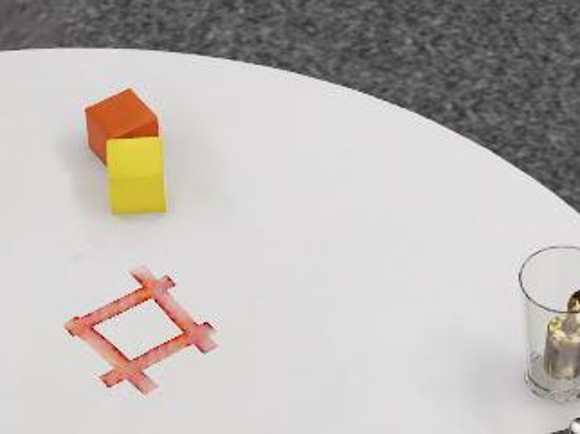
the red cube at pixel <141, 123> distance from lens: 2.4 metres.
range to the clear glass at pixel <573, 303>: 2.2 metres.
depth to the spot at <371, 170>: 2.5 metres.
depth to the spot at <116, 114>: 2.5 metres.
